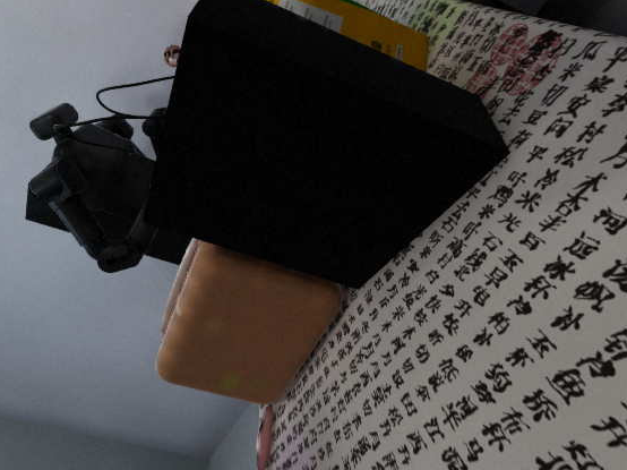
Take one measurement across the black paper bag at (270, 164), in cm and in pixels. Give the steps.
Physical size ≈ 28.3 cm
Endpoints: (232, 250), (331, 29)
Size in the image = √((331 − 232)² + (250 − 29)²) = 242 px
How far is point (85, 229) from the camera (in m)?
1.187
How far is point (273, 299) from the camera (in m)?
0.537
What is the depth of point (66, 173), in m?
1.150
